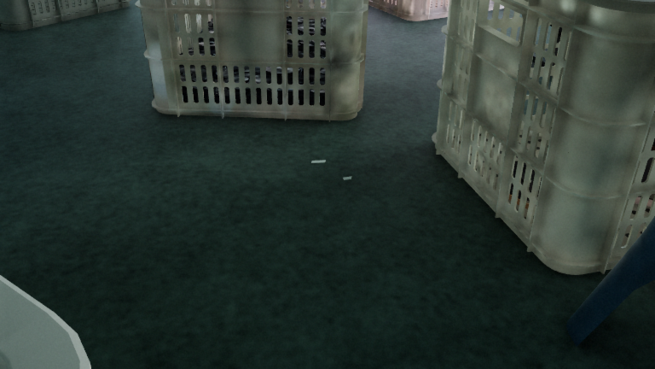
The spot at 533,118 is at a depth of 35.9 in.
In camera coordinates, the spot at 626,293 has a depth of 18.8 in.
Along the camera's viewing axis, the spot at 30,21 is 51.8 in out.
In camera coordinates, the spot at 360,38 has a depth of 35.1 in.
